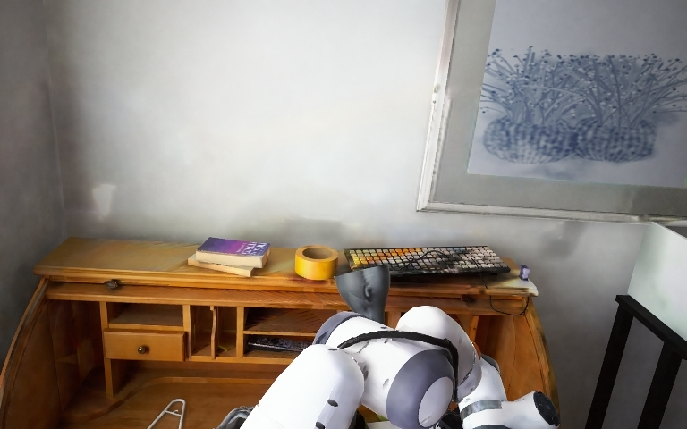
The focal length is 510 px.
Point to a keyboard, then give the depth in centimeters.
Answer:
(440, 265), 134.3 centimeters

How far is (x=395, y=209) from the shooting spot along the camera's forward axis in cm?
149.8

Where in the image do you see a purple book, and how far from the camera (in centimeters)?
(216, 248), 129.2 centimeters

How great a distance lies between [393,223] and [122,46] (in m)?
0.876

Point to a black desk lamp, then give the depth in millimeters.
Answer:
(361, 284), 1084 millimeters

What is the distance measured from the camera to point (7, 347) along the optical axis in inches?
47.08

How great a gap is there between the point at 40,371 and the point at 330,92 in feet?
3.271

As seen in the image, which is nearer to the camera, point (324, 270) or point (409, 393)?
point (409, 393)

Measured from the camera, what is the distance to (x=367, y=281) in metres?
1.084

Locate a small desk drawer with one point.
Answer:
(142, 347)

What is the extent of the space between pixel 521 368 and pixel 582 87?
78.1 cm

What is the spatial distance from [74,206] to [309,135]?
2.289ft

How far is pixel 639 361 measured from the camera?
1.719 metres

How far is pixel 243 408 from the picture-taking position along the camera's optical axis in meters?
1.270

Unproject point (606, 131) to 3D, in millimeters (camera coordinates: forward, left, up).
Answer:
(1445, -749, 235)

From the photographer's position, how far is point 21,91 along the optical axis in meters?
1.195

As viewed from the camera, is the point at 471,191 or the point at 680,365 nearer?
the point at 471,191

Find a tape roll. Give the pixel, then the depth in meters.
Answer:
(313,268), 1.259 meters

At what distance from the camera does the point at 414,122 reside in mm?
1419

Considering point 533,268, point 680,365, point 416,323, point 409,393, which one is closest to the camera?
point 409,393

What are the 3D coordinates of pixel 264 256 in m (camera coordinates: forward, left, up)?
(1.279, 0.199, -0.105)

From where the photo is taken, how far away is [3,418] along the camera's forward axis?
107.0 centimetres
